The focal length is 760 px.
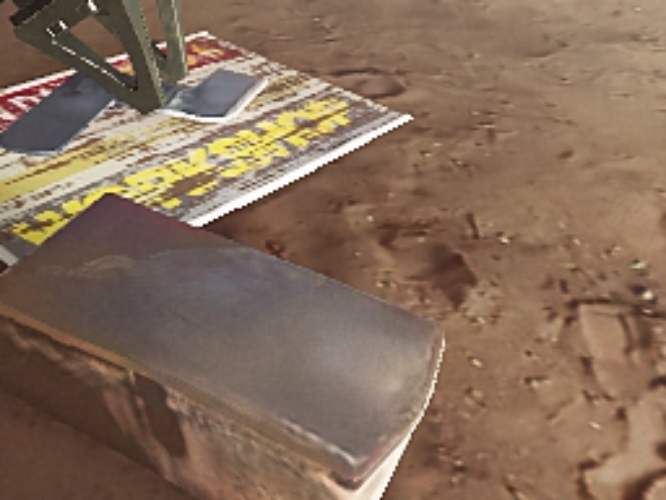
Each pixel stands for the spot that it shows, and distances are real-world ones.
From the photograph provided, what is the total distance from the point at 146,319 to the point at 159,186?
25.8cm

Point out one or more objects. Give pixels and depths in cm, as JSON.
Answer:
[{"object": "metal block", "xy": [279, 384], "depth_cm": 37.2}]

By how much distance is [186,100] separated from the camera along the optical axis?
16.64 inches

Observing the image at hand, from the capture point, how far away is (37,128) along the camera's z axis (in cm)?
37.0

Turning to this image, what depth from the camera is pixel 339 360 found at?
15.48 inches

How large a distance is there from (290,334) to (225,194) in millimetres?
262

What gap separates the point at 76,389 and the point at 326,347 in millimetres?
138

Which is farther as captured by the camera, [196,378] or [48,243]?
[48,243]

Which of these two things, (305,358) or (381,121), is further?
(381,121)

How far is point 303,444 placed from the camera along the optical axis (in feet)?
1.133

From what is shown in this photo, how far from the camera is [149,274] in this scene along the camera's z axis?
1.386 ft

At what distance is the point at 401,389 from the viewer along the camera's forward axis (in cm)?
38.5

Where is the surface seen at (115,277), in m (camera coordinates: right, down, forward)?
(-0.123, 0.015, 0.415)

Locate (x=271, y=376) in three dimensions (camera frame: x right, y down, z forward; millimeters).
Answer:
(-31, 63, 376)

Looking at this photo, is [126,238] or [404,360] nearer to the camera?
[404,360]

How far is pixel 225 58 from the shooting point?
88.2cm

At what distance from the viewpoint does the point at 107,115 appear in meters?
0.719

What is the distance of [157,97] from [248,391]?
0.163 meters
